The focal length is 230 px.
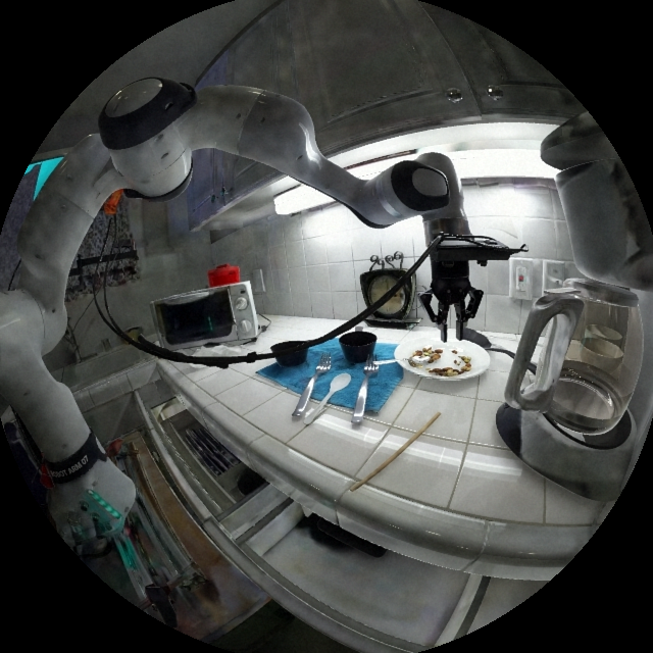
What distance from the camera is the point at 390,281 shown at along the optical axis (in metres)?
0.690

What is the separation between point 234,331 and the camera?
71.4 centimetres

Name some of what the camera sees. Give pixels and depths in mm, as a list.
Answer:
- silver fork [357, 417]: 322 mm
- white toaster oven [192, 324]: 678 mm
- white plate [408, 347]: 517 mm
- glass coffee pot [578, 337]: 126 mm

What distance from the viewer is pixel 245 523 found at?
11.10 inches

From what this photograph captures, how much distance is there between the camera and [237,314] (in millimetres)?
703

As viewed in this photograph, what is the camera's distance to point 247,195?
24.49 inches

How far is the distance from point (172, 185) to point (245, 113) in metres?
0.147

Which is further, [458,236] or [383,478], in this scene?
[458,236]

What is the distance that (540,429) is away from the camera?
159mm

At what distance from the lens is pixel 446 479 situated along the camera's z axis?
19.4 cm

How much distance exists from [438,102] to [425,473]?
1.856 feet

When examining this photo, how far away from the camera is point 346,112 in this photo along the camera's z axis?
34.4 centimetres

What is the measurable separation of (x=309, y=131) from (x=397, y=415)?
43.3 centimetres

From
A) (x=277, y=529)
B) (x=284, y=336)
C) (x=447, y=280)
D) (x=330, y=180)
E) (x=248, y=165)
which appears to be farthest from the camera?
(x=284, y=336)

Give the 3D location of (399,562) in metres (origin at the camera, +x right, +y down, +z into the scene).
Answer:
(0.108, 0.349, 0.206)

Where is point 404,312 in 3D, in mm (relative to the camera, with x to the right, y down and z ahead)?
(242, -43, 696)

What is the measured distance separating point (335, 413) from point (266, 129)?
41.5cm

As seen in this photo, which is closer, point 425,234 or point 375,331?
point 425,234
